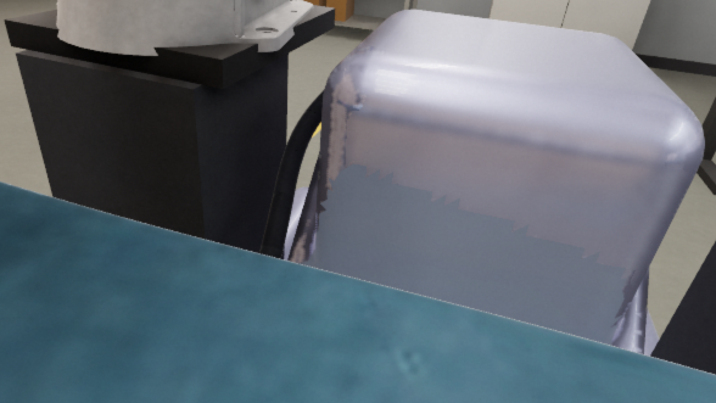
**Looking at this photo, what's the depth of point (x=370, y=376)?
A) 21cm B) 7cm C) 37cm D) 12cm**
D)

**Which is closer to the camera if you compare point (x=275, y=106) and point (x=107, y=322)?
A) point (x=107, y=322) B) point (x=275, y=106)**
A)

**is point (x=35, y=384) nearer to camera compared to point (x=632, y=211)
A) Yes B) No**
A)

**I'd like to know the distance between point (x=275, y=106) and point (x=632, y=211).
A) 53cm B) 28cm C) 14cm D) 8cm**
B)

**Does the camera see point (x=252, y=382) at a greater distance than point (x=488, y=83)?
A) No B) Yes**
A)

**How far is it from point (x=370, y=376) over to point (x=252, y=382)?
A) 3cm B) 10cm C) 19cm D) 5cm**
A)

